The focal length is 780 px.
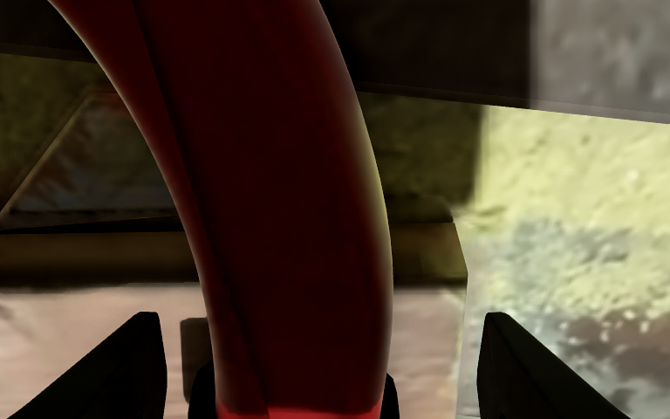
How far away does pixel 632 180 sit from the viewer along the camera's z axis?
142mm

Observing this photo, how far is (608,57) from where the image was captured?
11.5 cm

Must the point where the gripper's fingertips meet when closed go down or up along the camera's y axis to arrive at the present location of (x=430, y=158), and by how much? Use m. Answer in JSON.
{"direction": "up", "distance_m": 0.029}

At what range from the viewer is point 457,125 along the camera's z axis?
135mm

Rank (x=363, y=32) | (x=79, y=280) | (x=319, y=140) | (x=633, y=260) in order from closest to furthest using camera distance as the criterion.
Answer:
(x=319, y=140) < (x=363, y=32) < (x=79, y=280) < (x=633, y=260)

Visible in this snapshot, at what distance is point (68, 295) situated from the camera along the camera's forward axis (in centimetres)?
13.3

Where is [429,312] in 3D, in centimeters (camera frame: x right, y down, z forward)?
(1.7, 1.8, 13.7)

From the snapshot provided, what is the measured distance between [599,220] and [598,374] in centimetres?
4.2

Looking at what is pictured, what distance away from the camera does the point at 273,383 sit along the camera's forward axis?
0.379 feet

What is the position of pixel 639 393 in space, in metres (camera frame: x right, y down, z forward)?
(0.068, 0.041, 0.174)

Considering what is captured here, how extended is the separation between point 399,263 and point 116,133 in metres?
0.053

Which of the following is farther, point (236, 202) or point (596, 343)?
point (596, 343)

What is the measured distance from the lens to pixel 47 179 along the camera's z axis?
0.137 meters

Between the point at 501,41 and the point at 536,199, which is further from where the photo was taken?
the point at 536,199

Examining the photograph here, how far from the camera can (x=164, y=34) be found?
0.082m

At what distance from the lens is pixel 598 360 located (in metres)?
0.168

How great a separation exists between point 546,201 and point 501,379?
2.00 inches

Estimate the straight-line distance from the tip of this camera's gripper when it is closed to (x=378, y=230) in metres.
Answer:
0.025

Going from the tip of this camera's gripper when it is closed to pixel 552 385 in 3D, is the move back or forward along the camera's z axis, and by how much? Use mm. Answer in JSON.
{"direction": "back", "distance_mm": 29}

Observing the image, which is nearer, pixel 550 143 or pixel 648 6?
pixel 648 6

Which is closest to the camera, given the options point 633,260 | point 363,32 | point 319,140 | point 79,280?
point 319,140

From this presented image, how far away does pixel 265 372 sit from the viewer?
114mm

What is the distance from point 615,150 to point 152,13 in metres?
0.091

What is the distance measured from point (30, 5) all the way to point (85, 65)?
0.021 m

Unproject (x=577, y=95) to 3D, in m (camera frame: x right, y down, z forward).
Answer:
(0.036, -0.017, 0.116)

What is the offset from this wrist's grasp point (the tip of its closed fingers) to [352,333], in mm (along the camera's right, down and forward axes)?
(4, -3, -10)

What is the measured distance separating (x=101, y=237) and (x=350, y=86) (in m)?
0.068
